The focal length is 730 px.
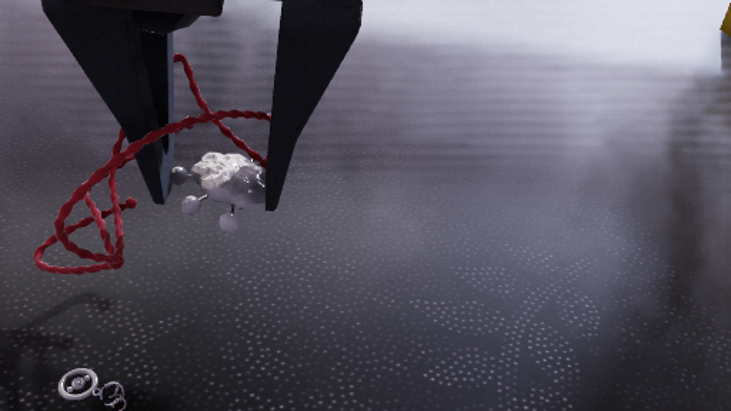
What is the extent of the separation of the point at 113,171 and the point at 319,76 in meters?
0.104

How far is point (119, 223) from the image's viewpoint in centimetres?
24.4

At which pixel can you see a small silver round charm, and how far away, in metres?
(74,384), 0.238 metres

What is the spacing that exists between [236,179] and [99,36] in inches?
2.70

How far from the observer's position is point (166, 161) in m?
0.232

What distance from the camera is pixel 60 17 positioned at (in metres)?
0.179

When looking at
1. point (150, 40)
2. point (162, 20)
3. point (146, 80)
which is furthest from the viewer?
point (150, 40)

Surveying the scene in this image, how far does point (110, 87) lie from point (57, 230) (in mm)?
41

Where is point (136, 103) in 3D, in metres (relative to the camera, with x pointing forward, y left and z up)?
(0.200, 0.063, 0.028)

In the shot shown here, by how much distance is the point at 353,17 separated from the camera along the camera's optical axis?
0.597 feet

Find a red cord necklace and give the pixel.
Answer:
(216, 179)

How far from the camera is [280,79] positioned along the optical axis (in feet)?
0.637

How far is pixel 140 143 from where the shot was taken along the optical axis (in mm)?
200

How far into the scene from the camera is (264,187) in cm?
23.7

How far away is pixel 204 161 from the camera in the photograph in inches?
9.62

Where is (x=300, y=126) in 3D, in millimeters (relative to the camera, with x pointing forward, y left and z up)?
(207, 18, 23)

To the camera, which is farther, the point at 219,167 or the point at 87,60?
the point at 219,167

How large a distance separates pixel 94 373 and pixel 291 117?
113 millimetres

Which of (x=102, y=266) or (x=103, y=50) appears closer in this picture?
(x=103, y=50)
